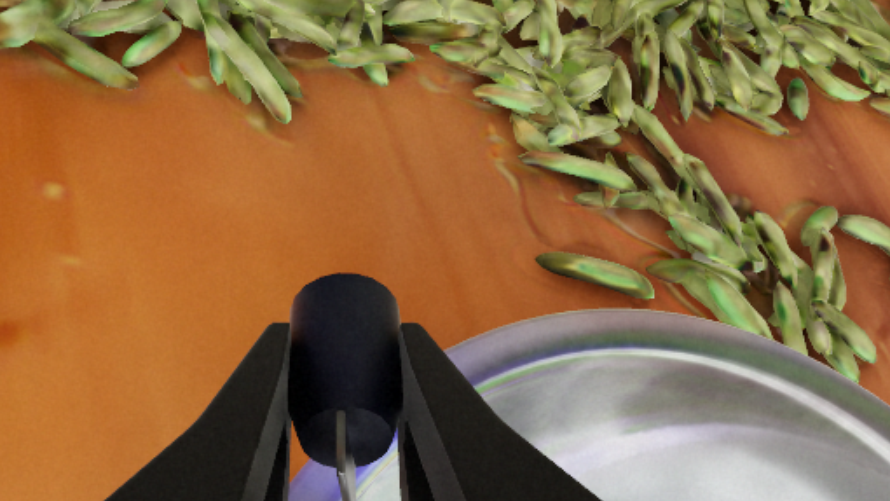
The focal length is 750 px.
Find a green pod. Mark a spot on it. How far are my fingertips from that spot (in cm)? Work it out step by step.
Where the fingertips would meet: at (344, 352), depth ≈ 11.8 cm
Green pod: at (143, 46), depth ≈ 29.3 cm
Ahead = object depth - fingertip depth = 29.3 - 11.8 = 17.5 cm
Right of the fingertips ≈ -8.2 cm
Down from the fingertips ≈ -9.4 cm
Distance = √(ahead² + right² + down²) = √(17.5² + (-8.2)² + (-9.4)²) = 21.5 cm
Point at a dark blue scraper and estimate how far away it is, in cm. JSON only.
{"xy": [330, 355], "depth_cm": 10.6}
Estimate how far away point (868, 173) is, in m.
0.357
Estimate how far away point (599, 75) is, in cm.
32.3
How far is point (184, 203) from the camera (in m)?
0.277
